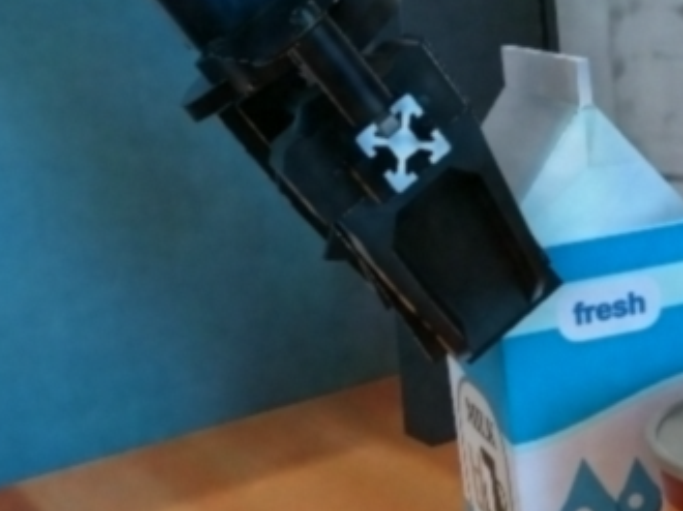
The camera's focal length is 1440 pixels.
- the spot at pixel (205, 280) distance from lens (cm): 41.9
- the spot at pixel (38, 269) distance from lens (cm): 39.6
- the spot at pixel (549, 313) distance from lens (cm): 24.4
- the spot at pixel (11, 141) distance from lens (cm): 38.8
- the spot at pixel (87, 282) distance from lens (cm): 40.3
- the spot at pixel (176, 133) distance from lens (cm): 40.9
